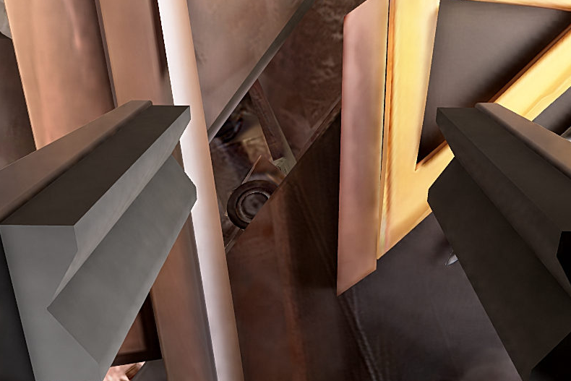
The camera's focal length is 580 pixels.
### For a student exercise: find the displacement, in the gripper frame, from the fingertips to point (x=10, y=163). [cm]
14 centimeters left, 5 centimeters down and 15 centimeters forward in the gripper frame.

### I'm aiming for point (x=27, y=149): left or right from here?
Left.

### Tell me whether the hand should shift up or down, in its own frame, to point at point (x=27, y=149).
To aim directly at point (x=27, y=149), the end effector must shift, in its own frame, down.

